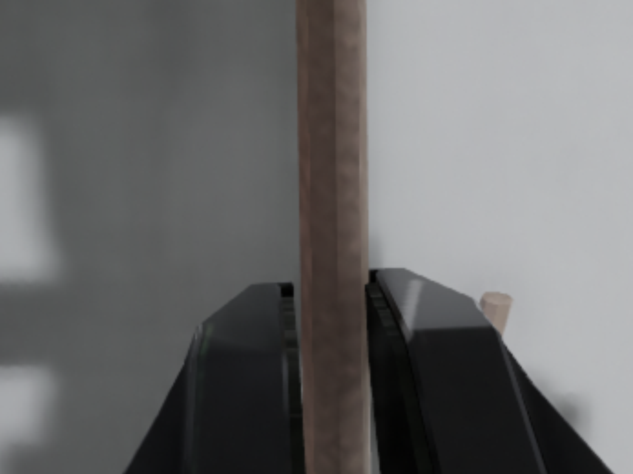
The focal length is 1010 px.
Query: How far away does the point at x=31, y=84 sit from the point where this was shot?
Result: 161 mm
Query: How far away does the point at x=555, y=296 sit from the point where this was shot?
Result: 177 mm
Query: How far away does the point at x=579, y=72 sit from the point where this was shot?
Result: 164 mm
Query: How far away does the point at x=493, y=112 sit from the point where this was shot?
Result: 166 mm
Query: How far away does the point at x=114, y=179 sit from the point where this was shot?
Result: 167 mm
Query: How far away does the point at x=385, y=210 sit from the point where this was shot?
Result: 171 mm
